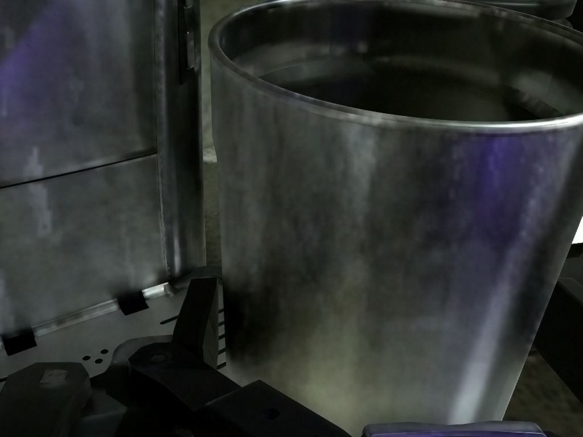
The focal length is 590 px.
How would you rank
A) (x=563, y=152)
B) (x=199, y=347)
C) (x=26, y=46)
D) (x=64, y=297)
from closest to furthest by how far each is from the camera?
(x=563, y=152) < (x=199, y=347) < (x=26, y=46) < (x=64, y=297)

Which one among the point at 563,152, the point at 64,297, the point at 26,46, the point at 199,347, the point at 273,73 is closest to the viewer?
the point at 563,152

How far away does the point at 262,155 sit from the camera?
0.099 meters

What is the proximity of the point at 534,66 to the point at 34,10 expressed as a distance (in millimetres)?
171

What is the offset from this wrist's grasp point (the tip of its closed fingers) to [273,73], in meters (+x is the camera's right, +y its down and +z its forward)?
(-0.028, -0.057, -0.026)

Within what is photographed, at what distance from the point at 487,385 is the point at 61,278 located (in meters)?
0.211

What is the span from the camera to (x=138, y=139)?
0.262 m

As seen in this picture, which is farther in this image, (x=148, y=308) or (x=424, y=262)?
(x=148, y=308)

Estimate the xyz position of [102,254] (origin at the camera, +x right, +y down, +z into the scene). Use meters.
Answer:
(-0.090, 0.017, 0.279)

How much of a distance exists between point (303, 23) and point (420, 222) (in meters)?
0.075

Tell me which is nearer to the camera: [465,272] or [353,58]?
[465,272]

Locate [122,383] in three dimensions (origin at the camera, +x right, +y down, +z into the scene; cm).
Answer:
(-3.2, 3.1, 11.2)

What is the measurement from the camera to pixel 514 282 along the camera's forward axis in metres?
0.105

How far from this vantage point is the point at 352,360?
113 millimetres

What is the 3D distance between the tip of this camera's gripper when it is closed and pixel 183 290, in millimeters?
159

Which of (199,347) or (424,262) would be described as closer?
(424,262)

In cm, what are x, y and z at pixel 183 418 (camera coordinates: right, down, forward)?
(-1.8, 3.3, 9.7)

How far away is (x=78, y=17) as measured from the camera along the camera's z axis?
0.222 metres

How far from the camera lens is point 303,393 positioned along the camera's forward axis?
4.85 inches

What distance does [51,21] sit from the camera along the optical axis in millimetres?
217

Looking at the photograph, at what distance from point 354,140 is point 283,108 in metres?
0.013

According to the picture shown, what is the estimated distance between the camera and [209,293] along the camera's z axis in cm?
14.3

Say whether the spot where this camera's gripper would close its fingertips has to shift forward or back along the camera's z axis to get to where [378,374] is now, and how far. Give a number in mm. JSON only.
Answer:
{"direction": "back", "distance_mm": 59}

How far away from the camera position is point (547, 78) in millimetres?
136

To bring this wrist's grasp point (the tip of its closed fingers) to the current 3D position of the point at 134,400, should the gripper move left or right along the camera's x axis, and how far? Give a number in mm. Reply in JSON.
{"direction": "left", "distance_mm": 52}

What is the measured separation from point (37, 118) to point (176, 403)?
171 millimetres
